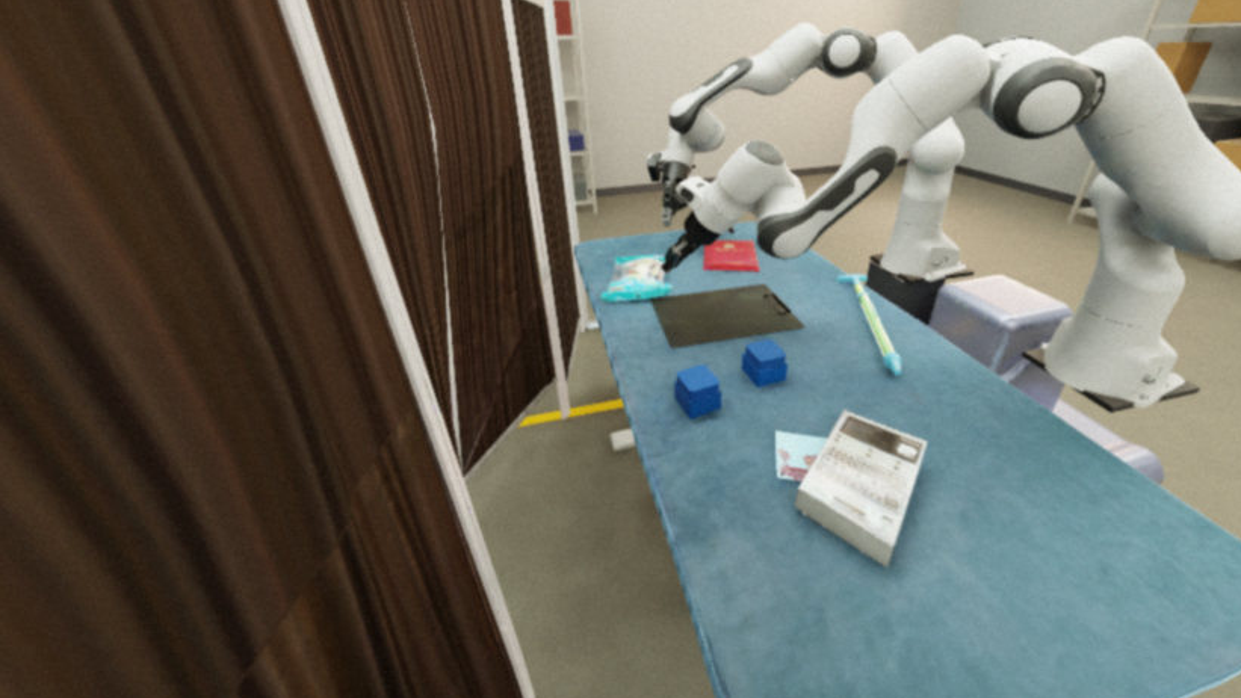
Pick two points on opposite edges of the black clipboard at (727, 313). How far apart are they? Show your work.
Real size ≈ 31.0 cm
Edge pixels: (660, 323), (787, 306)
Size in pixels = √((787 - 660)² + (323 - 306)²) = 128 px
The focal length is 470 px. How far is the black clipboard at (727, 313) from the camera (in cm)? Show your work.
Depth = focal length × real size / size in pixels = 470 × 31.0 / 128 = 113.8 cm
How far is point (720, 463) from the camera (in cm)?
71.5
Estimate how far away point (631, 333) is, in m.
1.04
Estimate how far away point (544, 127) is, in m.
1.64
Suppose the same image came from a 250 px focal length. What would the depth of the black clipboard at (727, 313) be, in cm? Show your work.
Depth = focal length × real size / size in pixels = 250 × 31.0 / 128 = 60.5 cm
